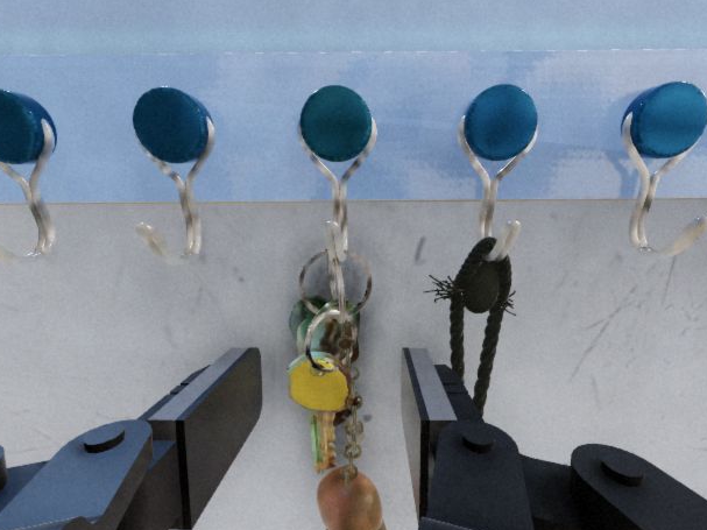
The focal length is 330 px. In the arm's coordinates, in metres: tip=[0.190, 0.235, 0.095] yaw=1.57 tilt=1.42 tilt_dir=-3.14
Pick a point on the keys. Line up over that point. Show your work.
Keys: pixel (329, 341)
Where the gripper would land: (332, 482)
Error right in the picture ≈ -0.002 m
Error up in the picture ≈ 0.010 m
Picture right, in the arm's axes = (cos(yaw), sin(yaw)) = (cos(1.57), sin(1.57)) = (0.001, 1.000)
Picture up, in the arm's axes = (-sin(yaw), cos(yaw)) = (-1.000, 0.001)
Move = error right × picture right + error up × picture up = -0.002 × (0.001, 1.000) + 0.010 × (-1.000, 0.001) = (-0.010, -0.002) m
New position = tip + move = (0.190, 0.235) + (-0.010, -0.002) = (0.180, 0.233) m
Distance to move = √((-0.010)² + (-0.002)²) = 0.010 m
Already lined up (within 0.02 m)? 0.010 < 0.02, so yes
